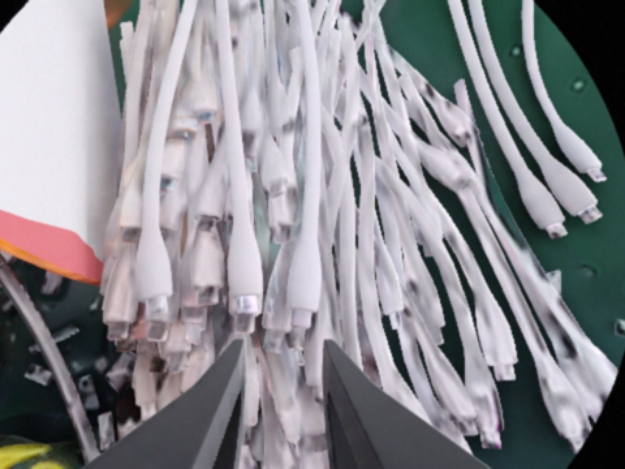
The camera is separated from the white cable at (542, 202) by 0.224 meters.
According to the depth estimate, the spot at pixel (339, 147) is 0.207 meters from the camera.
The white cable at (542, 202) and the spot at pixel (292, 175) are 0.124 meters apart.
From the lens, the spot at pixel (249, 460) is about 0.182 meters away.
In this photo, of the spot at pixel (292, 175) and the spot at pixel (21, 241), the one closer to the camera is the spot at pixel (21, 241).
